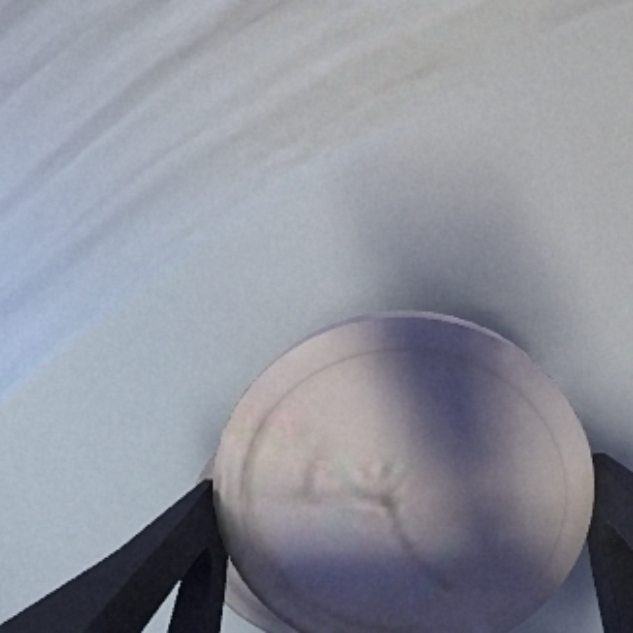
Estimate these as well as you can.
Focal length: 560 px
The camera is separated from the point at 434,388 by ten centimetres.
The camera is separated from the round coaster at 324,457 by eleven centimetres.
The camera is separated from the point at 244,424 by eleven centimetres.
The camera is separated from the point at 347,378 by ten centimetres.
